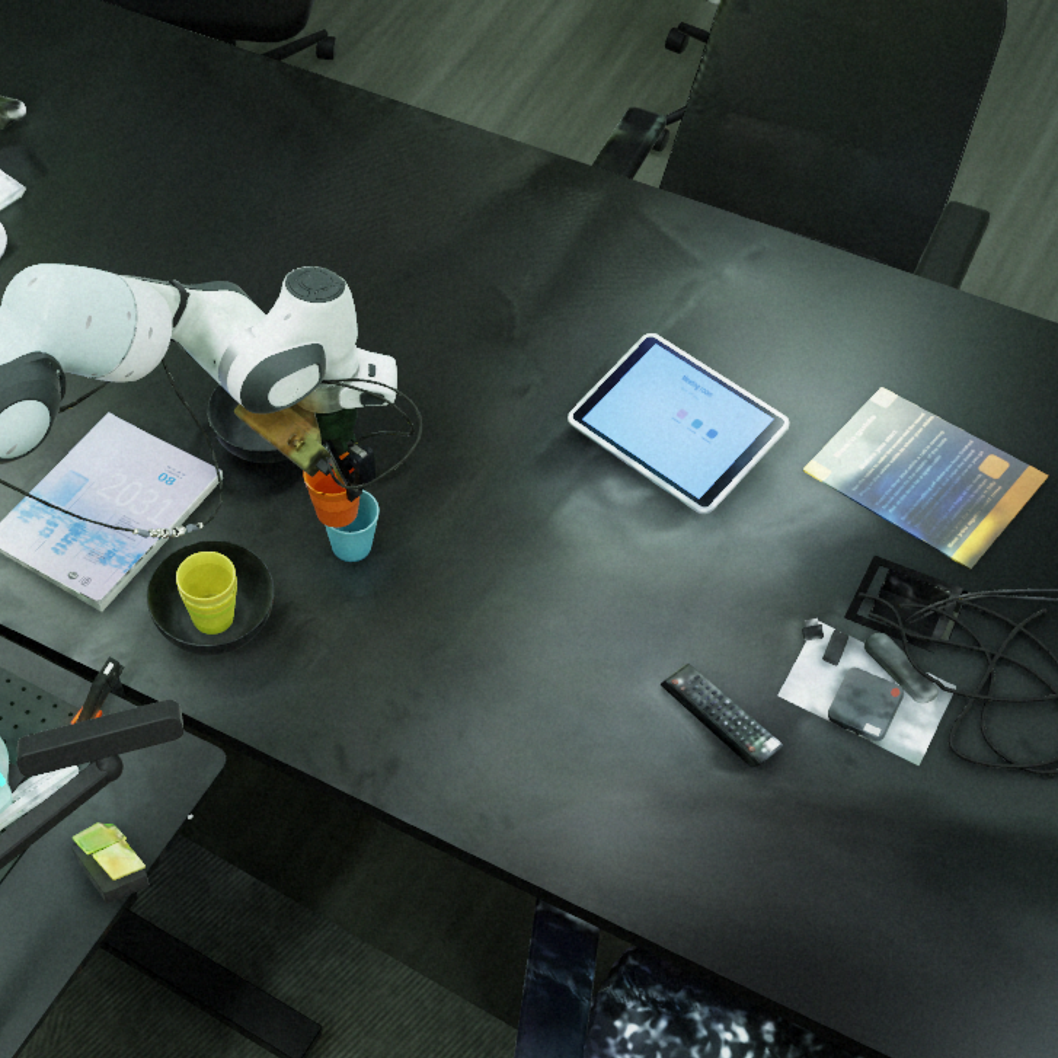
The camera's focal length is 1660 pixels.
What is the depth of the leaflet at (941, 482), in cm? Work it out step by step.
True size ≈ 26.7 cm
Endpoints: (844, 425), (1009, 523)
Apparent size = √((1009 − 844)² + (523 − 425)²) = 192 px
Distance from the camera = focal length × true size / apparent size = 1660 × 26.7 / 192 = 230.8 cm
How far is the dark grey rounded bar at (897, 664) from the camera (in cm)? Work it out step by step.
True size ≈ 11.6 cm
Endpoints: (869, 635), (932, 701)
Apparent size = √((932 − 869)² + (701 − 635)²) = 91 px
Distance from the camera = focal length × true size / apparent size = 1660 × 11.6 / 91 = 211.6 cm
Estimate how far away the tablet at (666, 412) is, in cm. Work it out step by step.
True size ≈ 25.8 cm
Endpoints: (607, 372), (749, 470)
Apparent size = √((749 − 607)² + (470 − 372)²) = 173 px
Distance from the camera = focal length × true size / apparent size = 1660 × 25.8 / 173 = 247.6 cm
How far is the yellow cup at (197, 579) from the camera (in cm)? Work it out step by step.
True size ≈ 7.8 cm
Endpoints: (176, 579), (235, 579)
Apparent size = 235 − 176 = 59 px
Distance from the camera = focal length × true size / apparent size = 1660 × 7.8 / 59 = 219.5 cm
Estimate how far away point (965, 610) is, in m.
2.23
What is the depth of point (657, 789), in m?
2.09
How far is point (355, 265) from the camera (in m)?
2.65
